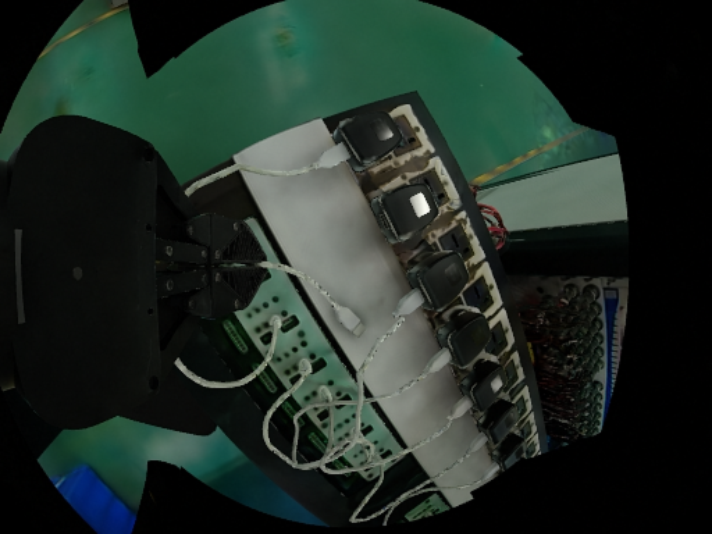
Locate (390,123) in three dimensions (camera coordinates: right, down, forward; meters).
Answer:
(0.029, -0.122, 0.221)

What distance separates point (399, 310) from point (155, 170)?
8.09 inches

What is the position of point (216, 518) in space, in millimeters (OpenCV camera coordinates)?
(-8, 14, 10)

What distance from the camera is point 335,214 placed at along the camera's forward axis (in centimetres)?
26.6

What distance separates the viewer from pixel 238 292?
152mm

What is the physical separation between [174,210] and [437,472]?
0.420 metres

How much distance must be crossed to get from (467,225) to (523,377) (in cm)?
25.2

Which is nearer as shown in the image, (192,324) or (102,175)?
(102,175)

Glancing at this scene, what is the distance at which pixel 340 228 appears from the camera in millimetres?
267

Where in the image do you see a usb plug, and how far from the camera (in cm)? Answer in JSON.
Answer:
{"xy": [348, 321], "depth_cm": 25.9}

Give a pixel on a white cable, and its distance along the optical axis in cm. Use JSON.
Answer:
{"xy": [228, 385], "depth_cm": 17.2}

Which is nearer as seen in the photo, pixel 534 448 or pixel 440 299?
pixel 440 299

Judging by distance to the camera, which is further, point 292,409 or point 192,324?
point 292,409

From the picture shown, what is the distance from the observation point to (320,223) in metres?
0.261

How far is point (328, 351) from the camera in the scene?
268mm

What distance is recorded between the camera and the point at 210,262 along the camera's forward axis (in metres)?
0.123

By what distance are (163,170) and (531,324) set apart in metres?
0.547

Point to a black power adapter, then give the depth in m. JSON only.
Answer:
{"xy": [362, 145], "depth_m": 0.212}

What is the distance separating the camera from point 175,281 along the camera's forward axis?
9.5cm

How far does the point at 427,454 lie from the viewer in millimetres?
307
